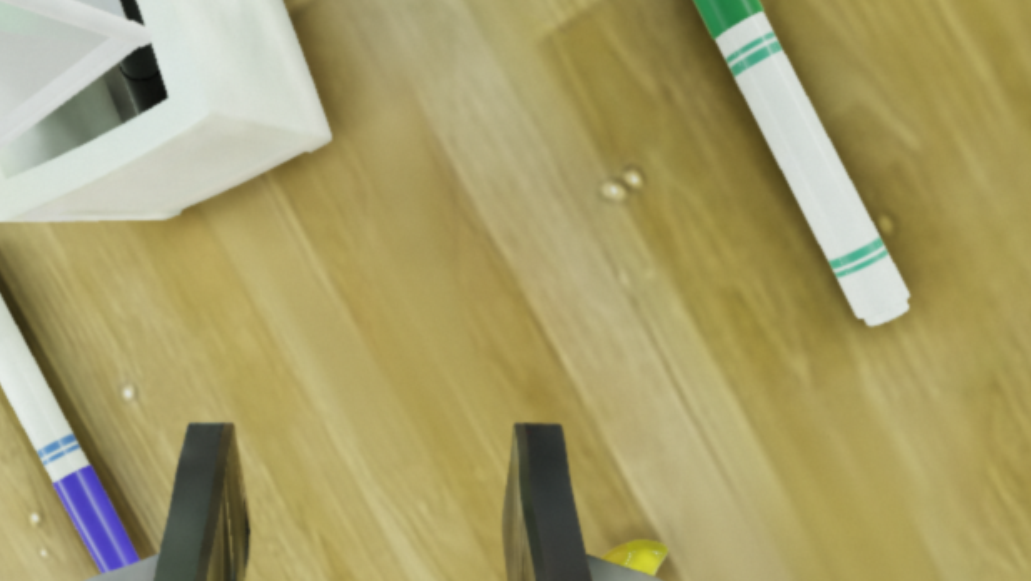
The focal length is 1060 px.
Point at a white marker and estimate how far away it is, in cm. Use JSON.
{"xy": [849, 226], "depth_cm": 29.2}
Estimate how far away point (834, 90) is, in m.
0.301
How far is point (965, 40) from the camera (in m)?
0.290
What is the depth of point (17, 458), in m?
0.395
